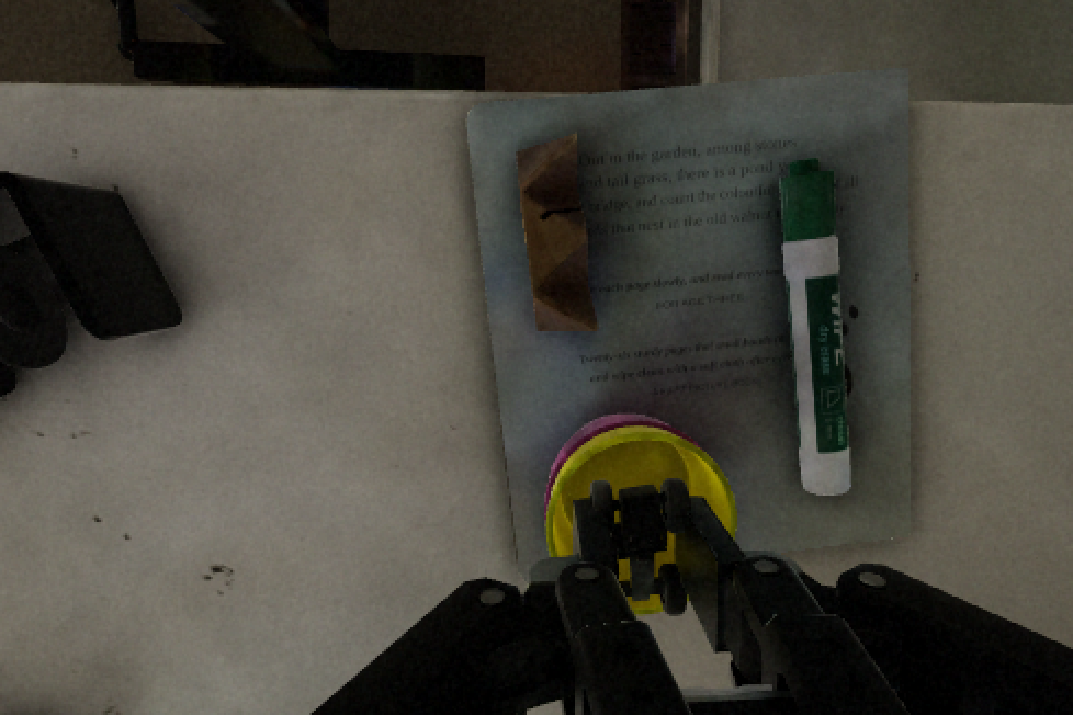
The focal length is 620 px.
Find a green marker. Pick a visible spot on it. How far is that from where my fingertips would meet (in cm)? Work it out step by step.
Where the fingertips would meet: at (637, 534), depth ≈ 16.6 cm
Green marker: at (806, 336), depth ≈ 21.8 cm
Ahead = object depth - fingertip depth = 21.8 - 16.6 = 5.2 cm
Right of the fingertips ≈ 6.6 cm
Down from the fingertips ≈ -5.5 cm
Total distance = sqrt(ahead^2 + right^2 + down^2) = sqrt(5.2^2 + 6.6^2 + (-5.5)^2) = 10.0 cm
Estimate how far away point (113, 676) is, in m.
0.251
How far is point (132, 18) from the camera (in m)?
1.152
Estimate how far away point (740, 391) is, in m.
0.235
